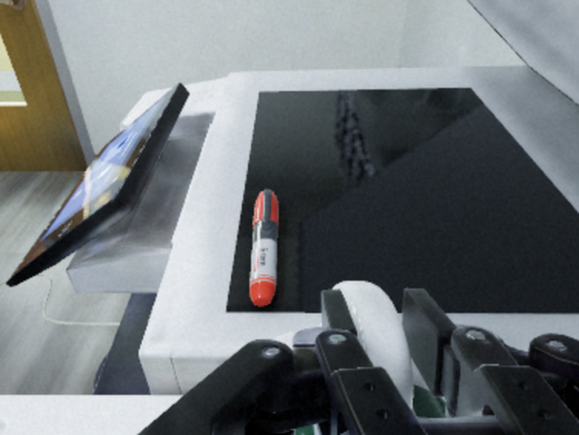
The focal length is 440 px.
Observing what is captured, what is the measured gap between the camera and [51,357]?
1490 millimetres

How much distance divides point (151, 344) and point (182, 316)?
30mm

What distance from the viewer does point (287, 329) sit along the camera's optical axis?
1.018 ft

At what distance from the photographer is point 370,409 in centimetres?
8.3

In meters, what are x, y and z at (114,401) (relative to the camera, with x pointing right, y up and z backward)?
(-0.116, -0.122, -0.283)

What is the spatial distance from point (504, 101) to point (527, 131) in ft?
0.316

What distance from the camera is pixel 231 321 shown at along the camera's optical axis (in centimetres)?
31.6

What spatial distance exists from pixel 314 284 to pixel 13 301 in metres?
1.783

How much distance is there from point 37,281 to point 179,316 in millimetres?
1778

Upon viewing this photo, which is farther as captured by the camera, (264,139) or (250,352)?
(264,139)

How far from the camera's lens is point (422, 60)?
1.789m

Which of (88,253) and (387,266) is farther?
(88,253)

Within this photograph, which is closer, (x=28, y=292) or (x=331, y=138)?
(x=331, y=138)

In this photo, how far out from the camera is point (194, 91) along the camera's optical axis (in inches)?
28.43

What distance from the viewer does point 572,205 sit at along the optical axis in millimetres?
424

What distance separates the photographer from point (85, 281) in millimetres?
446

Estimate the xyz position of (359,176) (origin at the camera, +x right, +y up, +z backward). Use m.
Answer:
(0.073, 0.043, -0.473)
